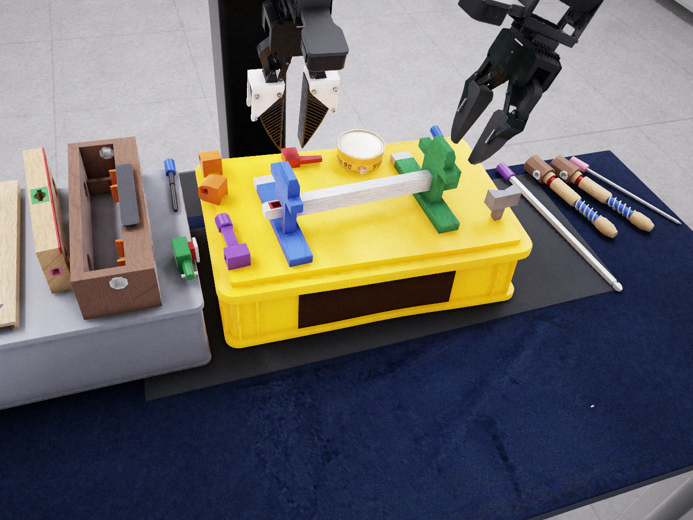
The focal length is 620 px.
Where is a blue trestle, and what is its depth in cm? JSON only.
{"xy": [281, 183], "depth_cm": 78.1}
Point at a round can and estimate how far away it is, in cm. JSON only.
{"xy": [360, 145], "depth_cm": 95.2}
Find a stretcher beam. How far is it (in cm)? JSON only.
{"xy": [340, 194], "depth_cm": 82.7}
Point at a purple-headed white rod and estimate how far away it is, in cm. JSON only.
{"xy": [504, 168], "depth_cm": 115.2}
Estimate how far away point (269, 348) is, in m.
0.853
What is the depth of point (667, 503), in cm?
120.3
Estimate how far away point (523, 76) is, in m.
0.759
